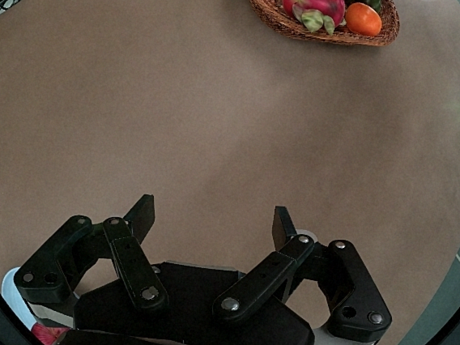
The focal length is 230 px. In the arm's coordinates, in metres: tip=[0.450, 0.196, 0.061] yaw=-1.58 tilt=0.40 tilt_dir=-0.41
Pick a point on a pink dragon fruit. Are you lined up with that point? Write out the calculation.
Pink dragon fruit: pixel (314, 12)
Where the gripper would land: (205, 194)
Offset right in the image ≈ 0.122 m
Offset up in the image ≈ 0.245 m
Image right, in the arm's axes = (cos(yaw), sin(yaw)) = (cos(-1.58), sin(-1.58)) = (-0.009, -1.000)
Image up, in the arm's axes = (-sin(yaw), cos(yaw)) = (1.000, -0.009)
Move = offset right × image right + offset up × image up = 0.122 × (-0.009, -1.000) + 0.245 × (1.000, -0.009) = (0.244, -0.124) m
Target = tip + move = (0.450, 0.196) + (0.244, -0.124) = (0.694, 0.072) m
Length of the move = √(0.244² + (-0.124)²) = 0.274 m
Lined up (within 0.02 m)? 0.274 ≥ 0.02, so no
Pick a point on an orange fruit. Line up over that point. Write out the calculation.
Orange fruit: pixel (355, 14)
Where the gripper would land: (205, 194)
Offset right in the image ≈ 0.230 m
Offset up in the image ≈ 0.305 m
Image right, in the arm's axes = (cos(yaw), sin(yaw)) = (cos(-1.58), sin(-1.58)) = (-0.009, -1.000)
Image up, in the arm's axes = (-sin(yaw), cos(yaw)) = (1.000, -0.009)
Move = offset right × image right + offset up × image up = 0.230 × (-0.009, -1.000) + 0.305 × (1.000, -0.009) = (0.303, -0.233) m
Target = tip + move = (0.450, 0.196) + (0.303, -0.233) = (0.753, -0.037) m
Length of the move = √(0.303² + (-0.233)²) = 0.382 m
Lined up to begin with (within 0.02 m)? 0.382 ≥ 0.02, so no
